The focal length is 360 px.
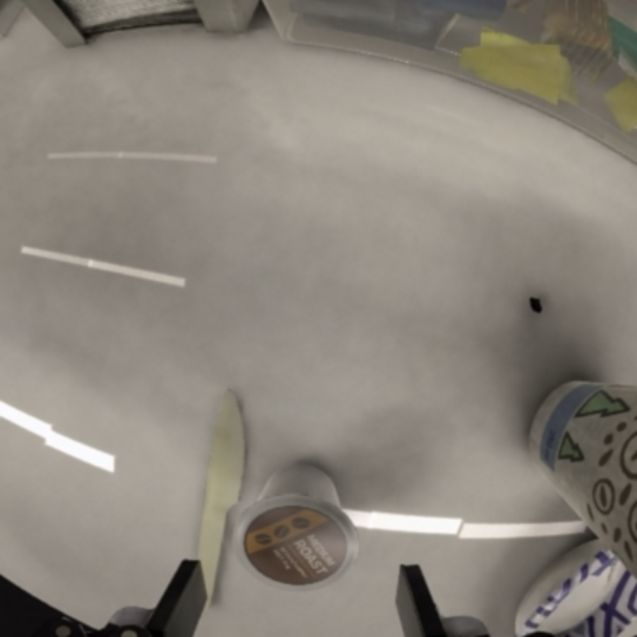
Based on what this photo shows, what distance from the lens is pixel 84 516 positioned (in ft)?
0.55

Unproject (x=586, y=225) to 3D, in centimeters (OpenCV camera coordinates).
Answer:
(15.3, -5.4, 16.3)

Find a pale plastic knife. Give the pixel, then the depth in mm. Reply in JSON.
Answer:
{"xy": [217, 495], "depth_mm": 164}

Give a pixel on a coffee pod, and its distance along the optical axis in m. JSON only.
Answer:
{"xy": [292, 516], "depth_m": 0.121}

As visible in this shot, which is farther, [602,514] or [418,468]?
[418,468]

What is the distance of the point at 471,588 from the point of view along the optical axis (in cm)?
16.8

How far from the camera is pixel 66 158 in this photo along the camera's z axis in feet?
0.54

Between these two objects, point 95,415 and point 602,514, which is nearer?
point 602,514

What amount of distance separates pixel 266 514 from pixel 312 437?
5.1cm

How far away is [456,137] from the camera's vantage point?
0.533 ft

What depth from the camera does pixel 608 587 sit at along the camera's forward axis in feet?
0.53

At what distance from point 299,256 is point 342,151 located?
56 mm

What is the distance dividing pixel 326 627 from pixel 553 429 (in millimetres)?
180

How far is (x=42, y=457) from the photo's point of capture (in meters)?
0.17

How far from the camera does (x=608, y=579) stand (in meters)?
0.16

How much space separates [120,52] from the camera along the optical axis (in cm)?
16.1

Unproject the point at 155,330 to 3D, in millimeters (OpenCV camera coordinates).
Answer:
(-80, 6, 165)

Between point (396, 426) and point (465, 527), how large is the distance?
79 mm
